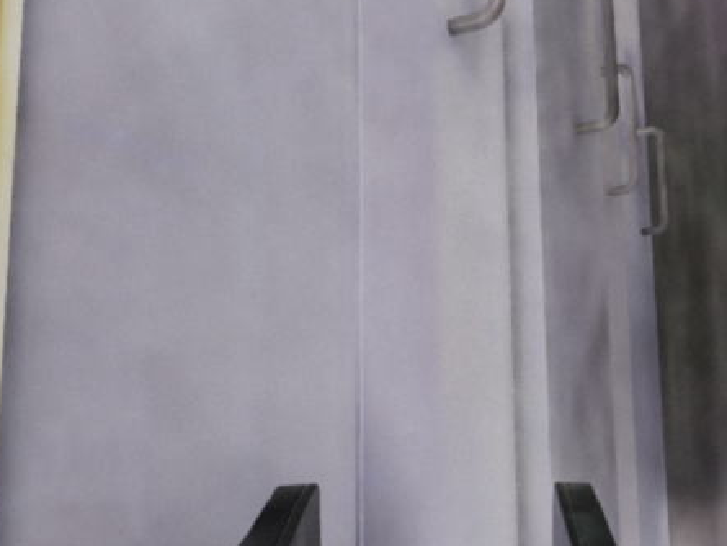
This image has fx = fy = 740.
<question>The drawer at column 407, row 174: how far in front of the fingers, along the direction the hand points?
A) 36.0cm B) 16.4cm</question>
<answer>B</answer>
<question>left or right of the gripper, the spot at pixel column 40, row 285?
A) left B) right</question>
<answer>A</answer>
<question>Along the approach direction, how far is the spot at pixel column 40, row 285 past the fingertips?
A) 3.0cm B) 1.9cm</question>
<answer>B</answer>
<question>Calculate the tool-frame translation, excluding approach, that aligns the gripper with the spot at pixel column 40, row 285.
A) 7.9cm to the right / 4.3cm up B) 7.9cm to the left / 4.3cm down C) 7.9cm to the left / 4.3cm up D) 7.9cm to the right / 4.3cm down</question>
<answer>C</answer>
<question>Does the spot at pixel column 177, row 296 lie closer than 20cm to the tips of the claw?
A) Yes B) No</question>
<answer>A</answer>
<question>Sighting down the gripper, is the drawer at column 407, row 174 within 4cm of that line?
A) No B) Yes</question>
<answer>A</answer>
